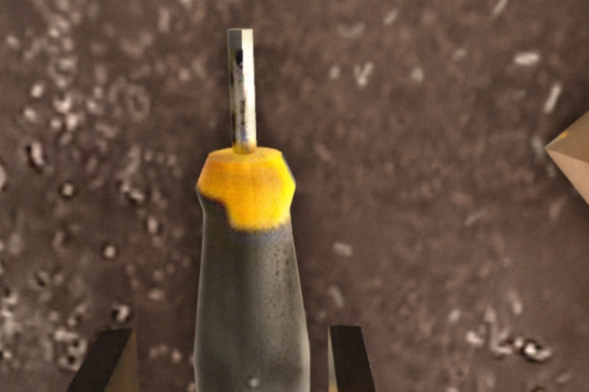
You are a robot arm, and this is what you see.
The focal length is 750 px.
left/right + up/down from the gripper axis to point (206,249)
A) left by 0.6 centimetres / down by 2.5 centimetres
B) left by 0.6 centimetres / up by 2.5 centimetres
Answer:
B
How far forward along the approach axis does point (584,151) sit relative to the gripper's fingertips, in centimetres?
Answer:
0.6 centimetres
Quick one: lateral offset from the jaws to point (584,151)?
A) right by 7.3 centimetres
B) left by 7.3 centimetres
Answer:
A
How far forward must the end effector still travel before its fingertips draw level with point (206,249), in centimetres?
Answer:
0.6 centimetres
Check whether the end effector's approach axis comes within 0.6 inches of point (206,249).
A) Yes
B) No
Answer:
B
